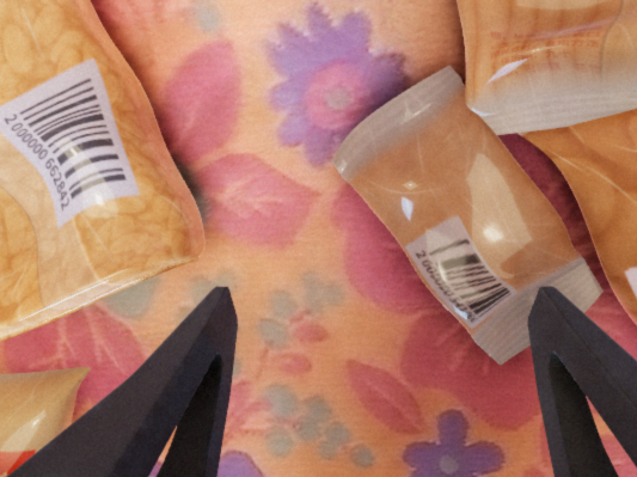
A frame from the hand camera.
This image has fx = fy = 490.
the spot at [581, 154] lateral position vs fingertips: 5 cm to the right
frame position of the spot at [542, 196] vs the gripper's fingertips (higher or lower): higher
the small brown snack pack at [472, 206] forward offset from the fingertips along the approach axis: 3 cm
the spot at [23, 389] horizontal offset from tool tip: 11 cm to the left
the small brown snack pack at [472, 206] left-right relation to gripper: right
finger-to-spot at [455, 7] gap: 8 cm
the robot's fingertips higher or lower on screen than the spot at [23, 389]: higher
